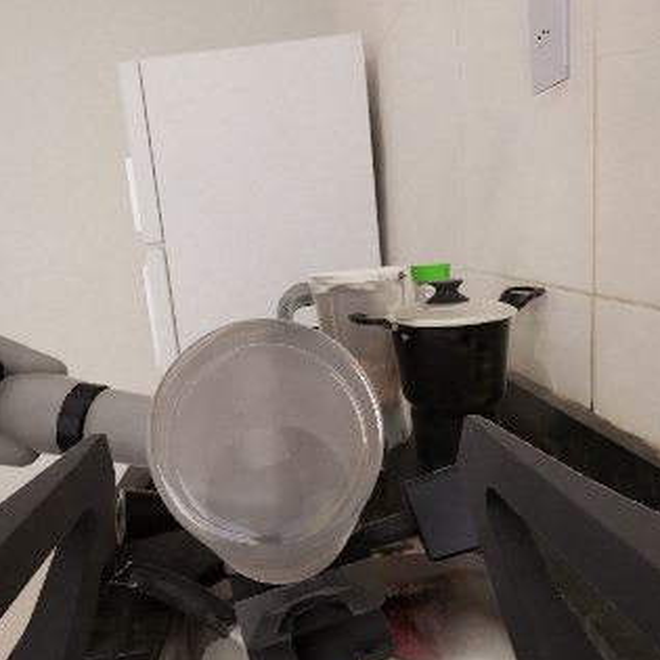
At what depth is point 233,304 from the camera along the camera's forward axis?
146.5cm

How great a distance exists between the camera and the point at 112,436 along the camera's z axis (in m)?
0.408

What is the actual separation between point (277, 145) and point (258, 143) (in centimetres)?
5.1

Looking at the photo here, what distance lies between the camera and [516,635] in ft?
0.330

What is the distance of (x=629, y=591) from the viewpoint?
70 mm

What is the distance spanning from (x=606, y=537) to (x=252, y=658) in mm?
219

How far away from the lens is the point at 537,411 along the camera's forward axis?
27.11 inches

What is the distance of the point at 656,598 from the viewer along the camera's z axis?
0.216 feet

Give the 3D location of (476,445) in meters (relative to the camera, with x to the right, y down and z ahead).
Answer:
(0.027, 0.022, 0.111)

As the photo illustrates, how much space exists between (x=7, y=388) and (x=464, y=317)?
45.9 centimetres

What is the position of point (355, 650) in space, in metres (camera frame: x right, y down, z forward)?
(0.008, 0.153, 0.266)

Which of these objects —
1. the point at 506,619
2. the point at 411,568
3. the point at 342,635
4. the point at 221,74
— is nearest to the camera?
the point at 506,619

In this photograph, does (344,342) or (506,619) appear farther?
(344,342)

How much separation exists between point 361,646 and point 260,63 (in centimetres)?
140.4

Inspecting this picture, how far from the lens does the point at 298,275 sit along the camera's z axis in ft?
4.831

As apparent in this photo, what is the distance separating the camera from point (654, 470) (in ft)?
1.613

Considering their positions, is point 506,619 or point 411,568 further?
point 411,568
